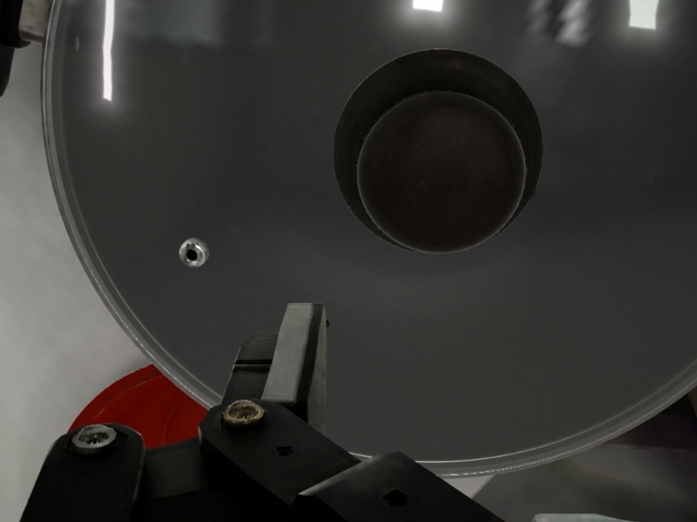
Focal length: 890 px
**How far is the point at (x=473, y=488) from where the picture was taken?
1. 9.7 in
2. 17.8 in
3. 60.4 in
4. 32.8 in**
2.

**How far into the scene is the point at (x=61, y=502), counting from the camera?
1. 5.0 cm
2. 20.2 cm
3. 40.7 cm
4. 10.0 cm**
4.

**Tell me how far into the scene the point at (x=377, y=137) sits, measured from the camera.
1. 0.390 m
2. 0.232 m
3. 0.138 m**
2.

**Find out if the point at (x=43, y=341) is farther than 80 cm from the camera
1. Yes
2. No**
2.

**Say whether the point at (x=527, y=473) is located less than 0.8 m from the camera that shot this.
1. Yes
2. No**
2.

